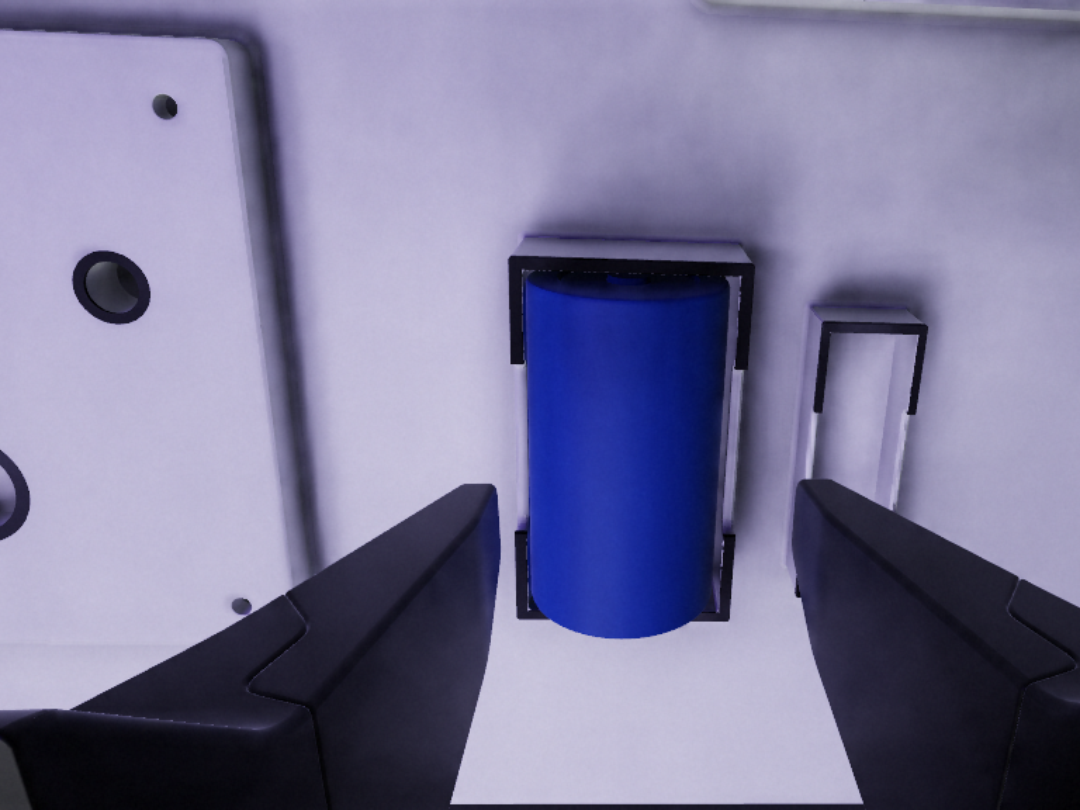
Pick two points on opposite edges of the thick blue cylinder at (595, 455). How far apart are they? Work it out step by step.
Real span: about 3.1 cm
Opposite edges: (528, 453), (719, 459)
Apparent span = sqrt((719 - 528)^2 + (459 - 453)^2) = 191 px
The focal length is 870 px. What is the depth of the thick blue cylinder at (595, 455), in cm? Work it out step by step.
Distance from the camera = focal length * real span / apparent span = 870 * 3.1 / 191 = 14.1 cm
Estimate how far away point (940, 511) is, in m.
0.176
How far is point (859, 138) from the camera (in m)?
0.150
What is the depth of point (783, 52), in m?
0.145
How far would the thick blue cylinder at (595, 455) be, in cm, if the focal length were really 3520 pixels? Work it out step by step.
Distance from the camera = focal length * real span / apparent span = 3520 * 3.1 / 191 = 57.1 cm
